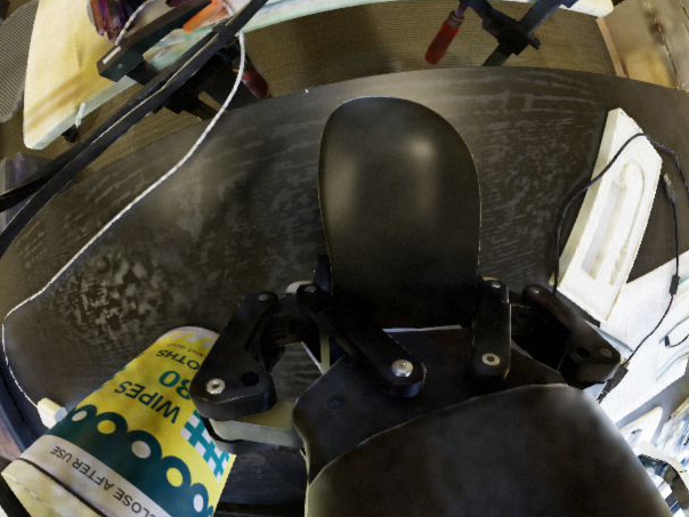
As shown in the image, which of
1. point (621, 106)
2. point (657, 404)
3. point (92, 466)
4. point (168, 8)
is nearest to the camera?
point (92, 466)

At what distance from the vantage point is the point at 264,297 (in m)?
0.114

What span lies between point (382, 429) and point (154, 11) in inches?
12.31

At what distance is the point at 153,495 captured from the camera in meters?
0.085

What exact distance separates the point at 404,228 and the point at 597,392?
99mm

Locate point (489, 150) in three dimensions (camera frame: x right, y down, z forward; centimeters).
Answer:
(11.8, -8.9, 21.8)

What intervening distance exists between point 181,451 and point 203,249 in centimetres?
15.4

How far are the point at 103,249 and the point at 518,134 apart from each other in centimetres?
38.8

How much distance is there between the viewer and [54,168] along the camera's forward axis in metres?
0.061

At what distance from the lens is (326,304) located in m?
0.110

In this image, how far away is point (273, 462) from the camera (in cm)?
26.2

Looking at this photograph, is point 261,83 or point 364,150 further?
point 261,83

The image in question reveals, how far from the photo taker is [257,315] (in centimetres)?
10.3

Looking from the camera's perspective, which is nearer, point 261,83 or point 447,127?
point 447,127

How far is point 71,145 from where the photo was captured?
2.845ft

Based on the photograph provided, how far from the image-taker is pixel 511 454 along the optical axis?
3.0 cm

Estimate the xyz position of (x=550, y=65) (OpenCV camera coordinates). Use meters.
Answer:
(0.828, -0.781, 0.857)
